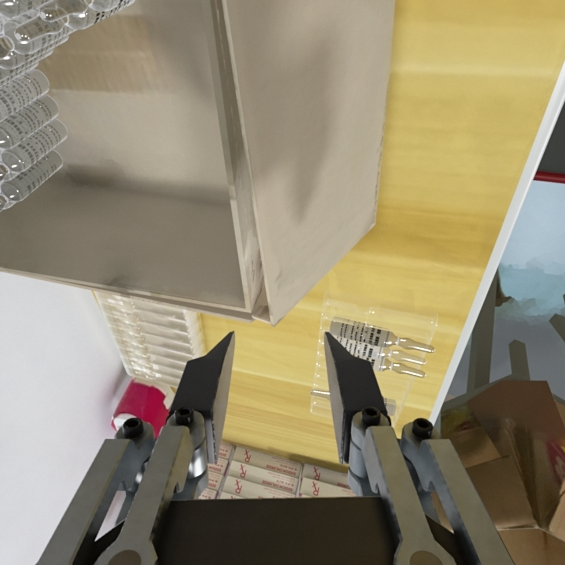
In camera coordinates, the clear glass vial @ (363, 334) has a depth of 39.6 cm.
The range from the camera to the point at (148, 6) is 26.4 cm.
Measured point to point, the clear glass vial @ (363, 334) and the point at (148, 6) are 29.3 cm apart.
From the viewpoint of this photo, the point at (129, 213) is 34.9 cm away.
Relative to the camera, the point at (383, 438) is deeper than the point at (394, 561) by 2.7 cm.
